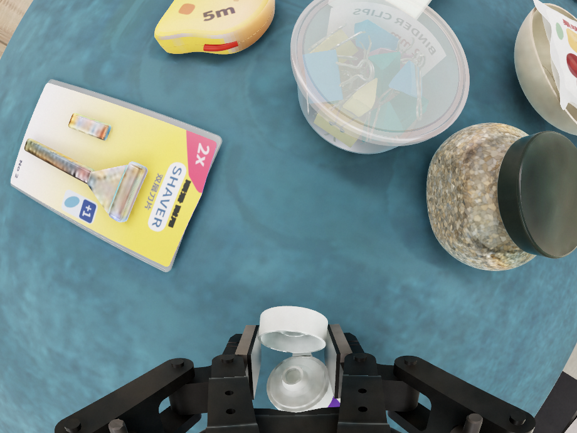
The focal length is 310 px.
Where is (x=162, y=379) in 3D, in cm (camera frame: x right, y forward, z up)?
(-4.3, 8.7, -5.3)

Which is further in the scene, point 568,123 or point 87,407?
point 568,123

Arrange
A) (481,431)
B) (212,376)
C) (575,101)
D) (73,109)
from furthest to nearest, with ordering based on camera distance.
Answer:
(73,109) → (575,101) → (212,376) → (481,431)

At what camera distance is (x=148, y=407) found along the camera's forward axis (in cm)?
7.5

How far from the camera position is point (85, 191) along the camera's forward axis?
0.197 metres

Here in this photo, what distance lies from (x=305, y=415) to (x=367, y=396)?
18 mm

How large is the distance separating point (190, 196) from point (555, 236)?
212mm

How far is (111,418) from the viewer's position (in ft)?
0.203

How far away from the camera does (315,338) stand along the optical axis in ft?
0.482

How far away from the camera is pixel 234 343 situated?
0.429ft

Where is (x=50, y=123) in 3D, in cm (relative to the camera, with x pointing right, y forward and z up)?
(-19.8, 19.6, 8.2)

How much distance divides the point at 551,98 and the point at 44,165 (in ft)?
1.279

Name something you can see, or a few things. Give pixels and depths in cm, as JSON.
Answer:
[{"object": "razor pack", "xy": [82, 167], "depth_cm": 18.5}]

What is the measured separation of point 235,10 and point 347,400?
0.215 m

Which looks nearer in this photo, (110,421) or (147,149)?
(110,421)

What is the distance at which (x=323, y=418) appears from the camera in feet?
0.232

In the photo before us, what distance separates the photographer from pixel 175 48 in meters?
0.188

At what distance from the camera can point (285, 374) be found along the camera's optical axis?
13.1 centimetres
